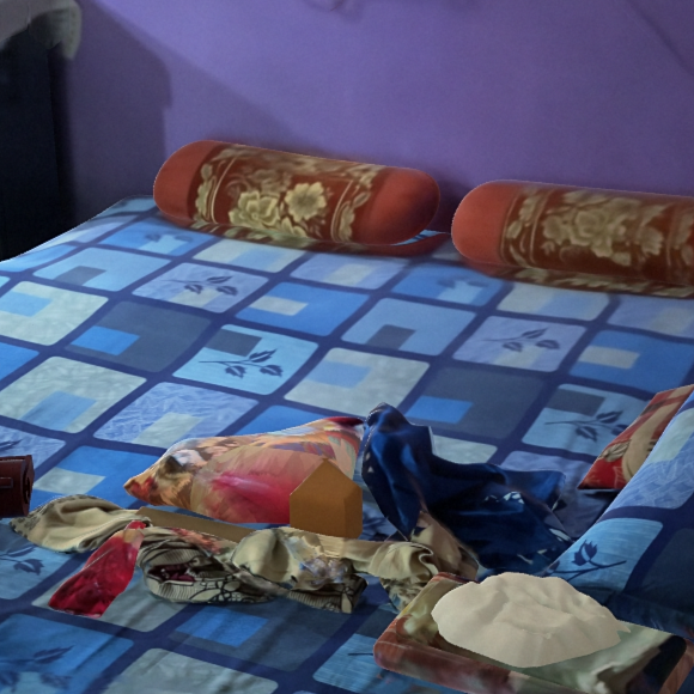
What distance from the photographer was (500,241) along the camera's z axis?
139.04 inches

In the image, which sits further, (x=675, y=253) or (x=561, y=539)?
(x=675, y=253)

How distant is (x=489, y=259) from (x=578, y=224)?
18.9 centimetres

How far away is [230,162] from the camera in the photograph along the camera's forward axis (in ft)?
12.434

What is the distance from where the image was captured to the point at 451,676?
2254 millimetres

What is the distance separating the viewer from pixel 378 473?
2569mm

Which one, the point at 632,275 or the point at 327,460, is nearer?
the point at 327,460

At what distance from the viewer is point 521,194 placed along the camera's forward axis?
3583mm

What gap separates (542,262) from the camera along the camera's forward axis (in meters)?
3.514

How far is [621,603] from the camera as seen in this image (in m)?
2.408

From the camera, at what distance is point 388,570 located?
96.32 inches

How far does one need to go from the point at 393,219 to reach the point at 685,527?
1338 mm

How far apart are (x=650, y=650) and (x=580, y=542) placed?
1.038ft

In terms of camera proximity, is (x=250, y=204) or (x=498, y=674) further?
(x=250, y=204)

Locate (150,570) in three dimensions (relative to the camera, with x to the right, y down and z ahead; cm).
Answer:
(-26.5, 30.0, 248.8)

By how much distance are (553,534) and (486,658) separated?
0.381 metres

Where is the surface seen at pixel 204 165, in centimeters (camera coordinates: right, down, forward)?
(-29.4, -37.2, 379.6)
